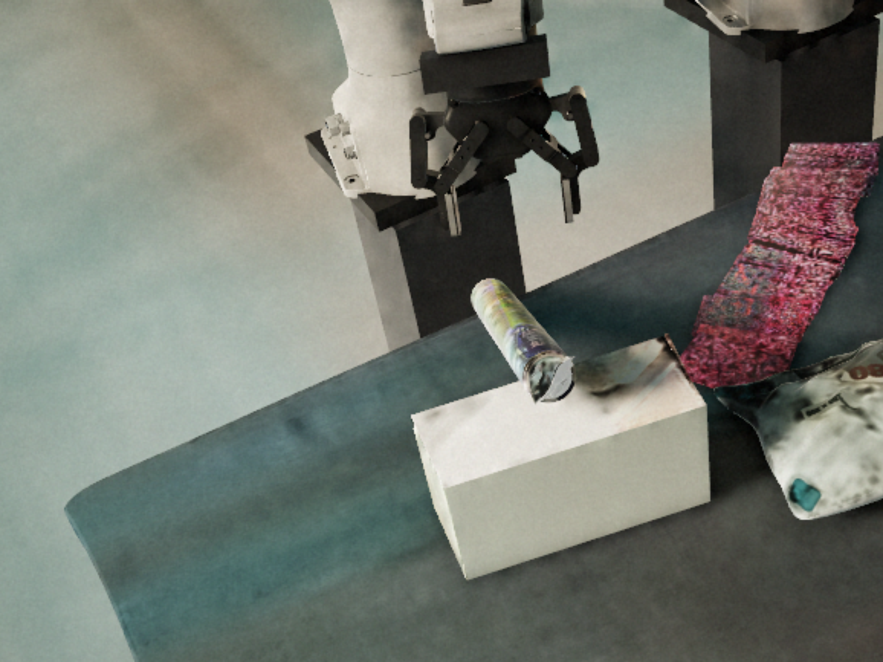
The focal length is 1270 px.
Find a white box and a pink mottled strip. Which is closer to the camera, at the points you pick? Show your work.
White box: at (495, 439), depth: about 95.1 cm
Pink mottled strip: at (767, 311), depth: about 114.5 cm
Compare the depths: 95.1 < 114.5
Closer to the camera: white box
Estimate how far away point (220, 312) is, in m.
2.55
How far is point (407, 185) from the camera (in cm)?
136.0
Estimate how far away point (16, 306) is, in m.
2.71
